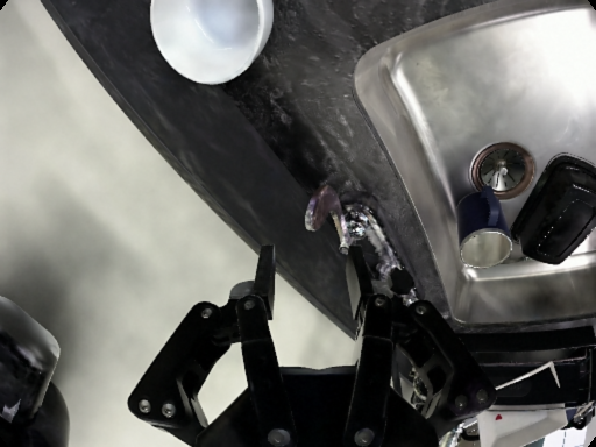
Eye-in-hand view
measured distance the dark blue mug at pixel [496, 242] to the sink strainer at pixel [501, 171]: 12.0 centimetres
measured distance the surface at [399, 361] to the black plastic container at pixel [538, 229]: 39.9 centimetres
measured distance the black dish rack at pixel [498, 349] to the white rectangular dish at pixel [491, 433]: 17.5 centimetres
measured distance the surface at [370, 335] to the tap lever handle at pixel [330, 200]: 12.9 centimetres
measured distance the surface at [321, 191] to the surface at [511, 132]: 31.5 centimetres
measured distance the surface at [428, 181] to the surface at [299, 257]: 23.6 centimetres
